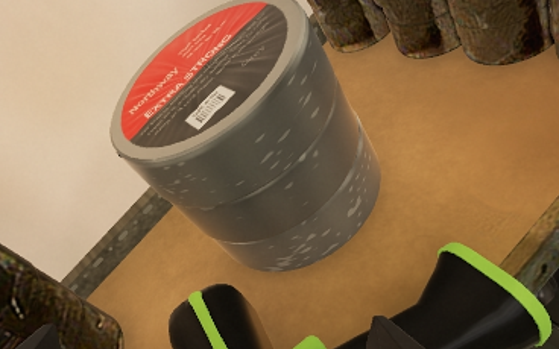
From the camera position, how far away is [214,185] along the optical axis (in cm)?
28.7

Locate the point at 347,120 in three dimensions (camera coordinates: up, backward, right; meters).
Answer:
(0.035, -0.337, 0.043)

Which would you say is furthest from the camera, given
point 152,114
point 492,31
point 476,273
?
point 492,31

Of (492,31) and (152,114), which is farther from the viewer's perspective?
(492,31)

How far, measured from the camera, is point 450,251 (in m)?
0.275

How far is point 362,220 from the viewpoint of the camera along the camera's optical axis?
367 mm

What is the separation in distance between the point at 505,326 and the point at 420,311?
0.129ft

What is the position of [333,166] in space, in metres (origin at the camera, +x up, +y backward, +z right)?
(0.005, -0.325, 0.033)

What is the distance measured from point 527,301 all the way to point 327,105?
14.9cm

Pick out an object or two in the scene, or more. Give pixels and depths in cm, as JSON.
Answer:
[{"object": "grey duct tape roll", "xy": [236, 111], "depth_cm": 26.9}]

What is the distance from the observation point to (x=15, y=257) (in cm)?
33.5

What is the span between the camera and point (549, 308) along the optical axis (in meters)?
0.761

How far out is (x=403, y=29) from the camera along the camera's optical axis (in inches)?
17.15

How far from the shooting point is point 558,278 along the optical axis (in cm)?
71.1

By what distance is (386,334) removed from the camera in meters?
0.127

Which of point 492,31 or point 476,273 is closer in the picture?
point 476,273

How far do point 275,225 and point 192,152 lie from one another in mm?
87

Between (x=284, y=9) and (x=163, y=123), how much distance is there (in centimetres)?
10.3
